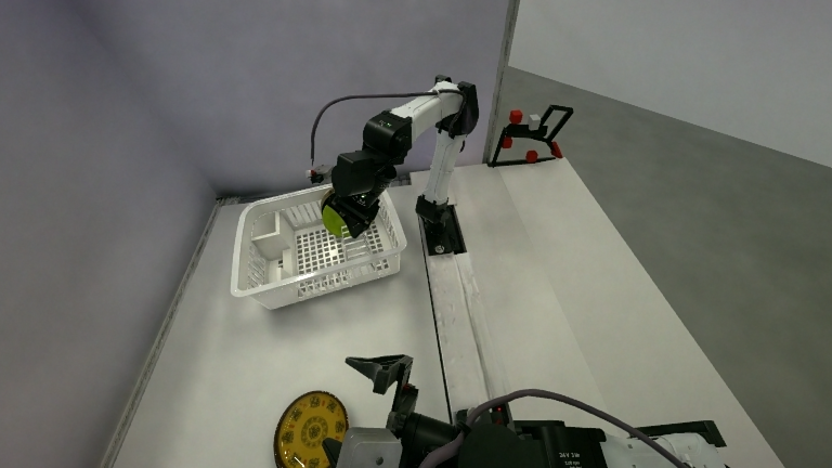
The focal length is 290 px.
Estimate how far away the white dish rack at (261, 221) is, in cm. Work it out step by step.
Actual size ≈ 31.9 cm
Opposite edges: (297, 191), (326, 293)
Size in pixels = √((326 − 297)² + (293 − 191)²) = 106 px
Depth = focal length × actual size ÷ size in pixels = 290 × 31.9 ÷ 106 = 87.3 cm
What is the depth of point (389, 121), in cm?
53.2
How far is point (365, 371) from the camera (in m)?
0.34
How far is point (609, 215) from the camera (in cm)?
195.9
